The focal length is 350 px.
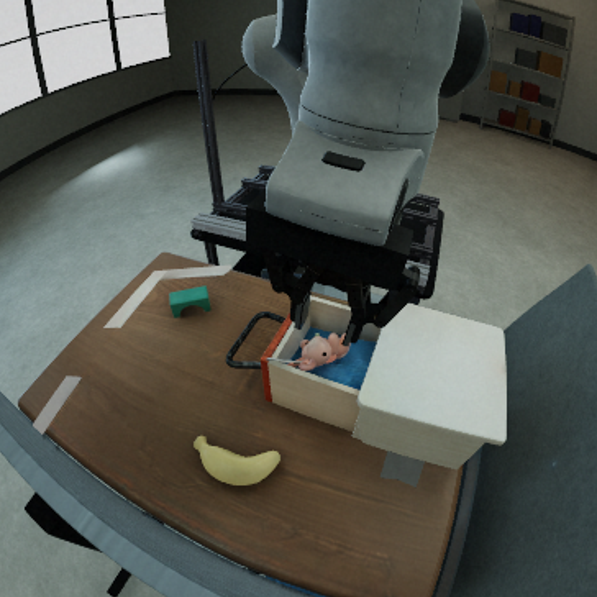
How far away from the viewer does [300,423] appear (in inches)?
15.73

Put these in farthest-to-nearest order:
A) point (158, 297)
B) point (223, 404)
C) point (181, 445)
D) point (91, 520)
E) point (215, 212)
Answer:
point (215, 212) > point (158, 297) > point (223, 404) > point (181, 445) > point (91, 520)

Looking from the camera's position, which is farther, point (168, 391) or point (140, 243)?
point (140, 243)

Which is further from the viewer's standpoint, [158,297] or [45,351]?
[45,351]

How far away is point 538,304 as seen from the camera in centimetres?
46.9

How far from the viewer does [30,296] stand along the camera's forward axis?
59.43 inches

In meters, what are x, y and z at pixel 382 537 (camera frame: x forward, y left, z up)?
(0.298, -0.089, -0.247)

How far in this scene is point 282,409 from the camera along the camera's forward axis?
41.4 centimetres

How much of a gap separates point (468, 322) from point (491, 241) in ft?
5.825

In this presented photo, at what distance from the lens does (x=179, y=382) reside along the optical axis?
1.435 ft

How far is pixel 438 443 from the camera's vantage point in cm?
32.1

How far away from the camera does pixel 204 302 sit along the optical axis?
51.7 centimetres

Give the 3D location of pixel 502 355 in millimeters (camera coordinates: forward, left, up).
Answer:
(340, -225, -65)

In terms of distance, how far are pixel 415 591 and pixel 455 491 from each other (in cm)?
12.2

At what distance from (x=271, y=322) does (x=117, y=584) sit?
90.1 centimetres

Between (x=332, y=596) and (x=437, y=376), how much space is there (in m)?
0.247

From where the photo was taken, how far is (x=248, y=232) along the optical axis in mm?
196

